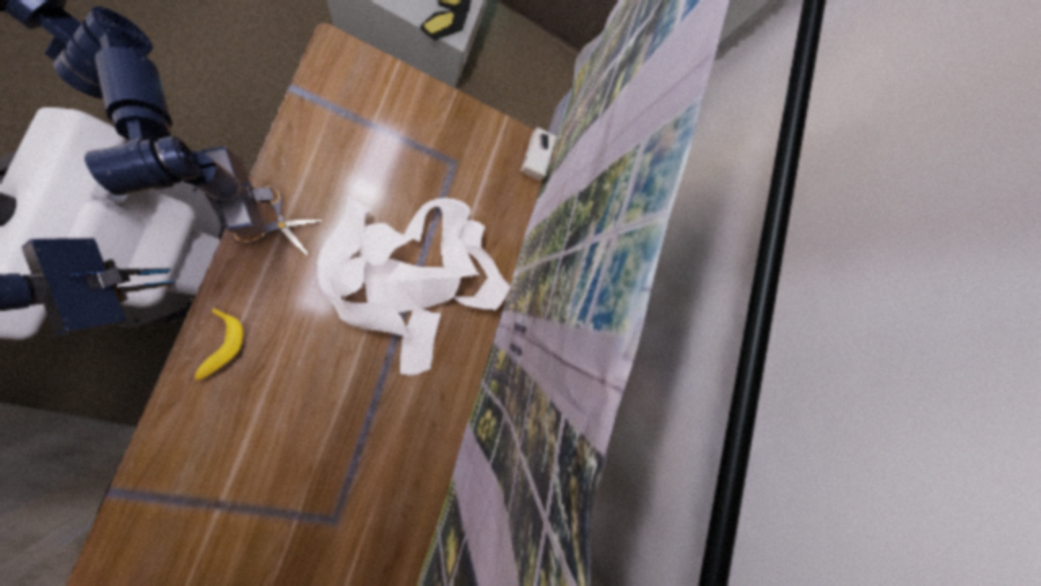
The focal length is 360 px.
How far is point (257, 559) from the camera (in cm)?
88.1
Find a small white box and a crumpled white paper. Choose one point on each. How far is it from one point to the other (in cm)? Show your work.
Small white box: at (545, 140), depth ≈ 112.6 cm
Crumpled white paper: at (425, 284), depth ≈ 97.2 cm
Offset in the image plane ≈ 56.4 cm
Depth offset = 112.6 − 97.2 = 15.4 cm
Total distance = √(offset in the image plane² + depth offset²) = √(56.4² + 15.4²) = 58.5 cm
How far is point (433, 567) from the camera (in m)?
0.901
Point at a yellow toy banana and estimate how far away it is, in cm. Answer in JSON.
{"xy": [226, 350], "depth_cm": 85.4}
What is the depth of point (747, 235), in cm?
138.7
